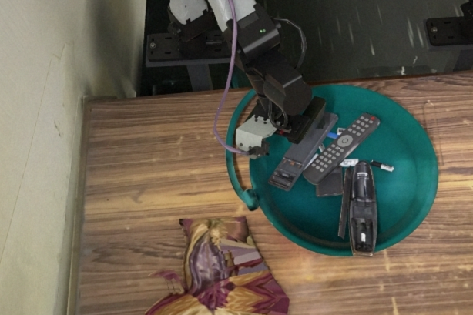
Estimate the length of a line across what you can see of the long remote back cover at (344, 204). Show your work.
Physical span ≈ 14.0 cm
Edge pixels: (341, 237), (349, 166)
Span in the image = √((349 - 341)² + (237 - 166)²) = 71 px
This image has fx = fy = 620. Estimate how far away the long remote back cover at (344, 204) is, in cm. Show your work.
Distance from the camera = focal length × physical span / span in the image = 620 × 14.0 / 71 = 122.3 cm
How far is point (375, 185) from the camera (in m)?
1.205
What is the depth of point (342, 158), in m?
1.185
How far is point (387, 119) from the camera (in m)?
1.264
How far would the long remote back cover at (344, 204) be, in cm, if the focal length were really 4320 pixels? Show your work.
Distance from the camera = focal length × physical span / span in the image = 4320 × 14.0 / 71 = 851.8 cm
